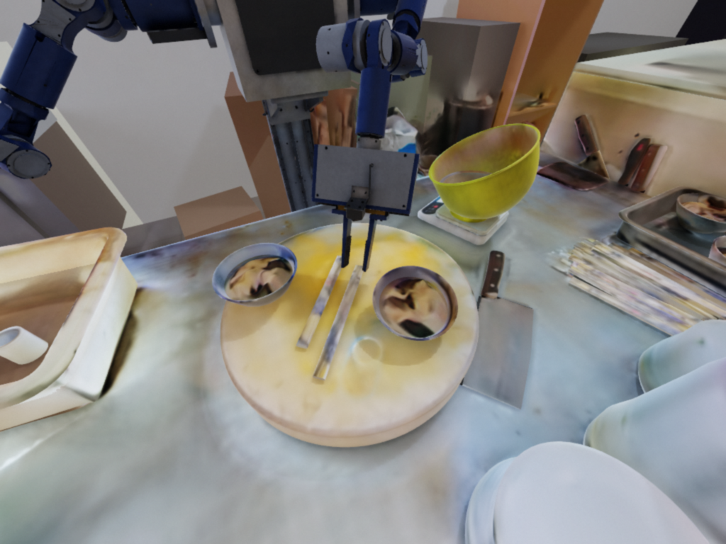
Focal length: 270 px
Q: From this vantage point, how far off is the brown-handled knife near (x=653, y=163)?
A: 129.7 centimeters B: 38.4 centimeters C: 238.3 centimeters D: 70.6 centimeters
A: D
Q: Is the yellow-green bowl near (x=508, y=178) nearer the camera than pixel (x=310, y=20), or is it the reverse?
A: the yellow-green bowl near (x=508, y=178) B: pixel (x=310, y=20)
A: A
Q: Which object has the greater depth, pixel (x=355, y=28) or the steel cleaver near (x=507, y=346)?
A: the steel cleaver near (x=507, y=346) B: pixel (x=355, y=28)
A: A
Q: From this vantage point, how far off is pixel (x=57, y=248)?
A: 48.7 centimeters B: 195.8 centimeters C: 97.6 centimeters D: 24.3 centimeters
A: A
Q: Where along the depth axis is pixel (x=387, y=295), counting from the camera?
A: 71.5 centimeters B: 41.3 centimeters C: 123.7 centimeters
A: B
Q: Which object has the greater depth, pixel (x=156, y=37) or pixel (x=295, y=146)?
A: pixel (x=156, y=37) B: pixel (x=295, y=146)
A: B
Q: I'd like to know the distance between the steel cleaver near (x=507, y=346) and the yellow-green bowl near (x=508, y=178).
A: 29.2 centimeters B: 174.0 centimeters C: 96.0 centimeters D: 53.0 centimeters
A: A
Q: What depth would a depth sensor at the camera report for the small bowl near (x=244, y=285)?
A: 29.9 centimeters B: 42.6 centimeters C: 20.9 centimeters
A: B
